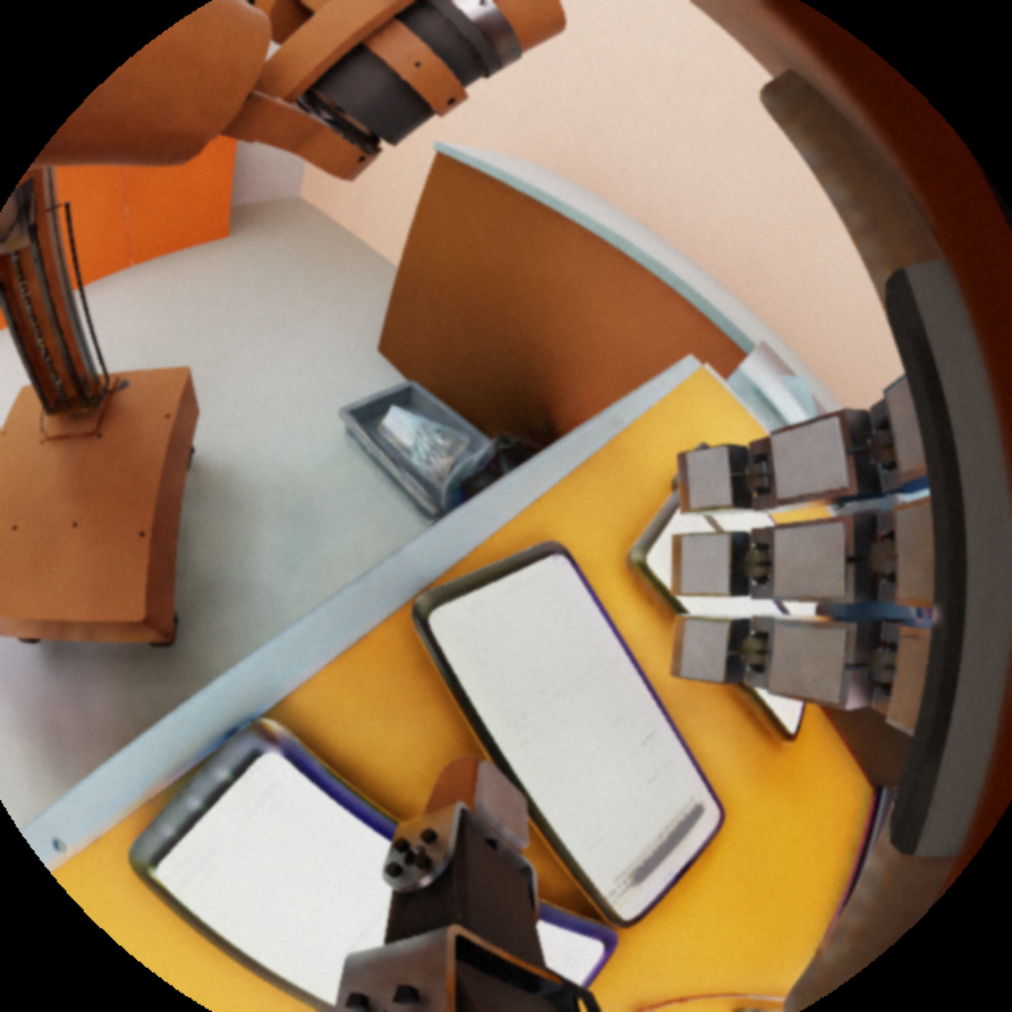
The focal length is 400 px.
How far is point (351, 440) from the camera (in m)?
1.178
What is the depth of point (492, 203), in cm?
84.8
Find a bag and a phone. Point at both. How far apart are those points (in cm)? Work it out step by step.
Bag: pixel (424, 445), depth: about 105.5 cm
Phone: pixel (589, 688), depth: about 15.1 cm
Offset in the image plane: about 34.6 cm
Depth offset = 105.5 - 15.1 = 90.4 cm
Straight-line distance = sqrt(offset in the image plane^2 + depth offset^2) = sqrt(34.6^2 + 90.4^2) = 96.8 cm
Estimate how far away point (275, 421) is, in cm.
111.7
